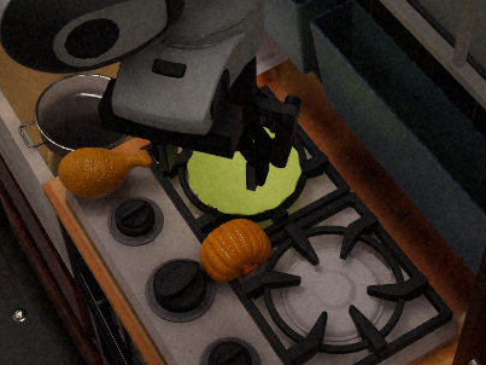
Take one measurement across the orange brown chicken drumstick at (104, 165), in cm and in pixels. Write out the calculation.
Physical size ≈ 4.4 cm
Edge pixels: (104, 148), (104, 195)
Apparent size = 195 - 148 = 47 px
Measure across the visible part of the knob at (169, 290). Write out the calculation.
Physical size ≈ 6.3 cm
Edge pixels: (145, 290), (215, 290)
Apparent size = 215 - 145 = 70 px
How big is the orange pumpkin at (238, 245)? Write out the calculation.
Physical size ≈ 6.3 cm
Edge pixels: (205, 271), (261, 229)
Apparent size = sqrt((261 - 205)^2 + (271 - 229)^2) = 70 px
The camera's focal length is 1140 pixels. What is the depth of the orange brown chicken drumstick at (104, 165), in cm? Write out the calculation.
Depth = focal length * physical size / apparent size = 1140 * 4.4 / 47 = 106.7 cm
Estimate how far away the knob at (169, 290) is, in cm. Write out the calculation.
Depth = focal length * physical size / apparent size = 1140 * 6.3 / 70 = 102.6 cm
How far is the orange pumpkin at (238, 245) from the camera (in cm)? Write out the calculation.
Depth = focal length * physical size / apparent size = 1140 * 6.3 / 70 = 102.6 cm
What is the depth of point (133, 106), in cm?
71.3
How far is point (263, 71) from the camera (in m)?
1.187
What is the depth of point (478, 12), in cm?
169.9
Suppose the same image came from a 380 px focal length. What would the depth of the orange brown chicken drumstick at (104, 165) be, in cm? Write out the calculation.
Depth = focal length * physical size / apparent size = 380 * 4.4 / 47 = 35.6 cm
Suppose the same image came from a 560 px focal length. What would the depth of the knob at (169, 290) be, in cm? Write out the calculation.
Depth = focal length * physical size / apparent size = 560 * 6.3 / 70 = 50.4 cm
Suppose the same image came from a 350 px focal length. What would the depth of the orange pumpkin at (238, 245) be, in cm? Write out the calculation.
Depth = focal length * physical size / apparent size = 350 * 6.3 / 70 = 31.5 cm
